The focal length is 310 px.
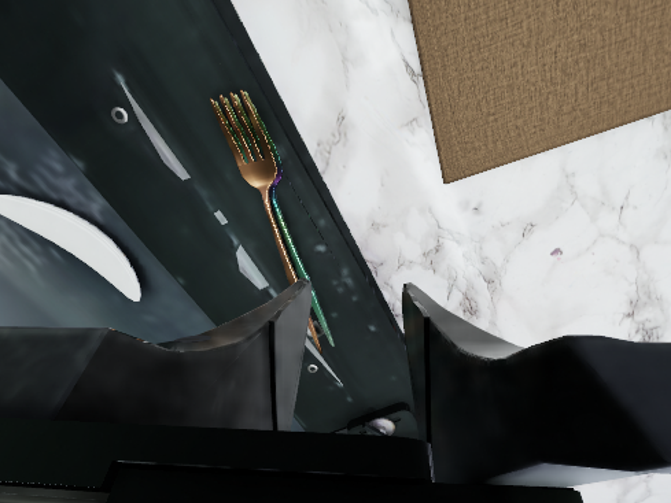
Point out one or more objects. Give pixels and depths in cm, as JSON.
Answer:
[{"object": "copper fork", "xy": [264, 174], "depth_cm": 21.6}, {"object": "rainbow fork", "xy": [283, 225], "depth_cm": 22.4}, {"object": "white crescent", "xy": [61, 230], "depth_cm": 22.5}]

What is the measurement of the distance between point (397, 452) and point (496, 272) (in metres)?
0.26

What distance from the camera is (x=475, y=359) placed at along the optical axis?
0.06 meters

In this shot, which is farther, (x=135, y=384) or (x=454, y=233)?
(x=454, y=233)

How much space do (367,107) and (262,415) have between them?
18.4 cm

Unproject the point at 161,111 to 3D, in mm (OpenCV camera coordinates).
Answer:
(-109, -87, 205)

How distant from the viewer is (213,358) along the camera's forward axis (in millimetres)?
63

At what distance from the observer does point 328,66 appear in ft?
0.63

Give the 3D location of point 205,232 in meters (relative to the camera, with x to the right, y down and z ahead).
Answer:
(-0.096, -0.013, 0.236)

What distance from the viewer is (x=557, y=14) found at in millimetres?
180

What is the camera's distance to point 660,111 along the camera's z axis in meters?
0.20

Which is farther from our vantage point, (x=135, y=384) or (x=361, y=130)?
(x=361, y=130)

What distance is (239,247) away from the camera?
0.24m

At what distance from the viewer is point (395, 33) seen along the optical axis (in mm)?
186

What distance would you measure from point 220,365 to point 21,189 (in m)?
0.26

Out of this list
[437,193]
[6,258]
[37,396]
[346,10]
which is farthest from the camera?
[6,258]

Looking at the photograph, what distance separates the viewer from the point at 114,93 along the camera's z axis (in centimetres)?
20.1

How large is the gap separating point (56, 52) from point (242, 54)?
0.349ft
